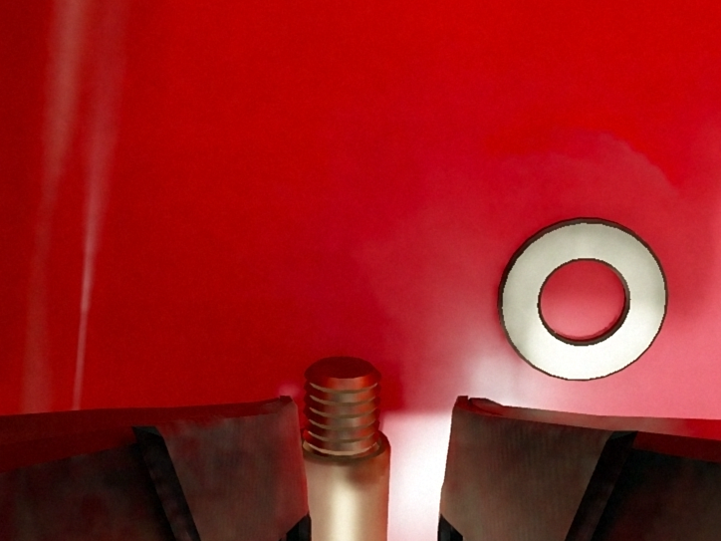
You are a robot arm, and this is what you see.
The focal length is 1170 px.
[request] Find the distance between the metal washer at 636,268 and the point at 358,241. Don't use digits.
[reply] Twenty-seven millimetres
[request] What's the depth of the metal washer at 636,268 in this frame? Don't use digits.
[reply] One hundred thirteen millimetres
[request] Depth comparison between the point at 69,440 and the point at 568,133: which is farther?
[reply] The point at 568,133
